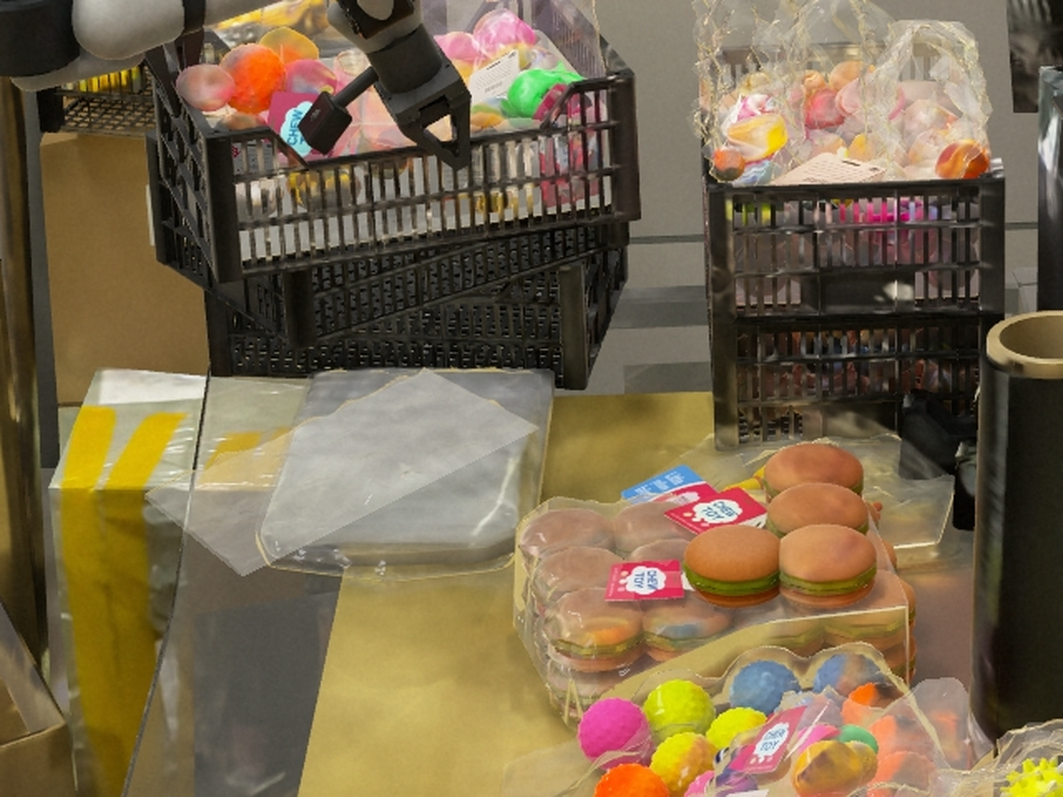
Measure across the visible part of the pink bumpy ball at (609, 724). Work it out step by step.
Real size ≈ 5.6 cm
Endpoints: (578, 736), (640, 713)
Size in pixels = √((640 - 578)² + (736 - 713)²) = 66 px
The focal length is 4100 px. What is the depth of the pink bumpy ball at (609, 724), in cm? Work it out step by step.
Depth = focal length × real size / size in pixels = 4100 × 5.6 / 66 = 347.9 cm
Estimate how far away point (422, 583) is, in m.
3.730
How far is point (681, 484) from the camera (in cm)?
378.8
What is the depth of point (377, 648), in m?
3.626
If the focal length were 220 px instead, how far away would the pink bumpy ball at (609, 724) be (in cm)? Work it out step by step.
Depth = focal length × real size / size in pixels = 220 × 5.6 / 66 = 18.7 cm
